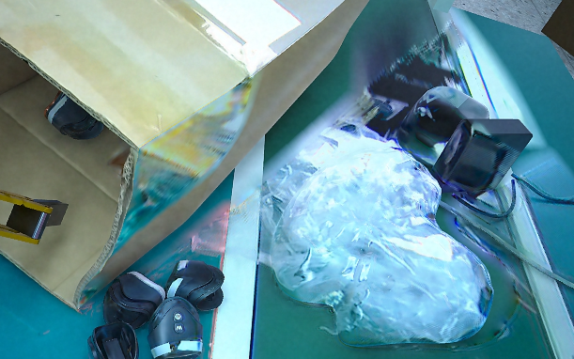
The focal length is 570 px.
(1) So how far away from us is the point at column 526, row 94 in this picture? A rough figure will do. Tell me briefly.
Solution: The point at column 526, row 94 sits about 123 centimetres away.
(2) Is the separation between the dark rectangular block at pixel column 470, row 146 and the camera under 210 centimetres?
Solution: Yes.
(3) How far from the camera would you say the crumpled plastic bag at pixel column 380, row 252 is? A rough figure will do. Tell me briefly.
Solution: Depth: 67 centimetres.
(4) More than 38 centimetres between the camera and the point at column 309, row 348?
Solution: Yes.
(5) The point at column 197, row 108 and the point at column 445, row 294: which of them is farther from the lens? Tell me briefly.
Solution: The farther one is the point at column 445, row 294.
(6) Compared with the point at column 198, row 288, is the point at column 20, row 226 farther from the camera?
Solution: No.
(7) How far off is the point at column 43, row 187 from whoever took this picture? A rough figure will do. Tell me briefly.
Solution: I'd estimate 64 centimetres.
